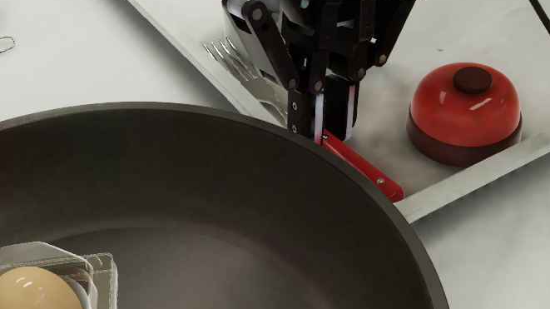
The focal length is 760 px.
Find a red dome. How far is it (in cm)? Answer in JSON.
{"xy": [459, 122], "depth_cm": 43.9}
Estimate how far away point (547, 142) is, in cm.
43.4
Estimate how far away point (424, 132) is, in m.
0.45
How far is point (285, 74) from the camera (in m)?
0.41
